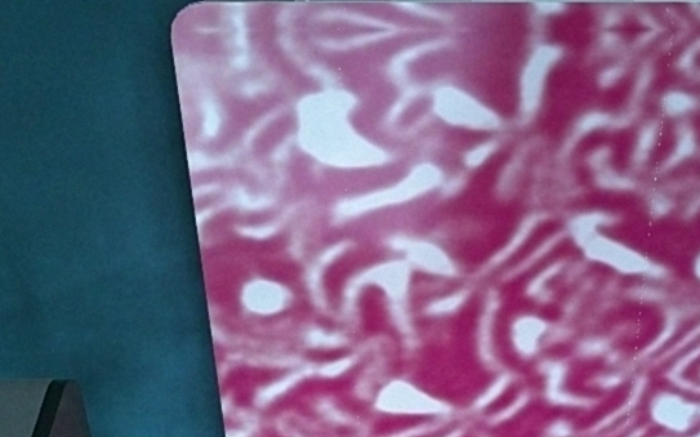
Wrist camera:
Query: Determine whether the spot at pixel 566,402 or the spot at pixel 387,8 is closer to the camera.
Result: The spot at pixel 387,8.
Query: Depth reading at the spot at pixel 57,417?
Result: About 12.9cm.
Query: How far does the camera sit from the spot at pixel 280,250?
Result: About 13.4cm.
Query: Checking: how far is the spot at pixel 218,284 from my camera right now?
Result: About 13.7cm.
